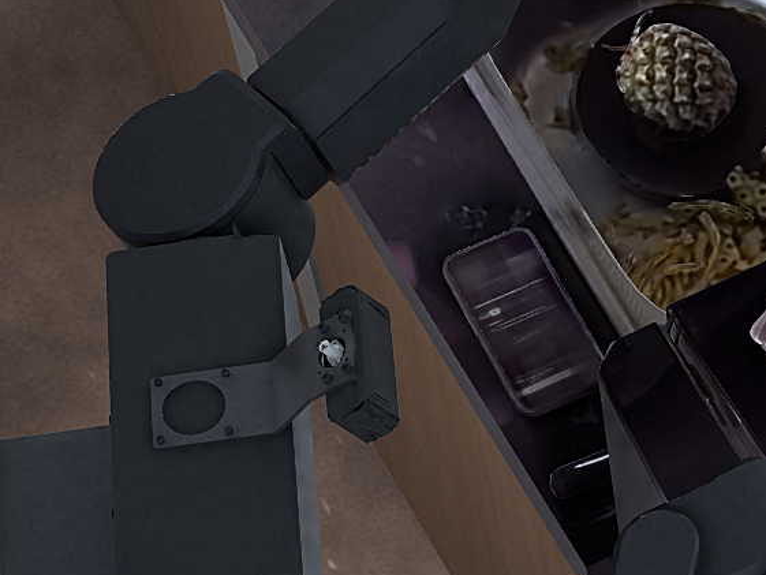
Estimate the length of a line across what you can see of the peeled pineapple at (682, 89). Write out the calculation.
Actual size ≈ 11.7 cm
Edge pixels: (636, 25), (711, 129)
Size in the image = √((711 − 636)² + (129 − 25)²) = 128 px
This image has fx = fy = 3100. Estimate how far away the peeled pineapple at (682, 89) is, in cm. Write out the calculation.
Depth = focal length × actual size / size in the image = 3100 × 11.7 / 128 = 283.4 cm
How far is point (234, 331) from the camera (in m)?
1.949
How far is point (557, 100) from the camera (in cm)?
282.1
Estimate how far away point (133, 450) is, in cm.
190.6
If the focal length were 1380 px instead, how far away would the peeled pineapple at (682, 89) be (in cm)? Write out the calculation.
Depth = focal length × actual size / size in the image = 1380 × 11.7 / 128 = 126.1 cm
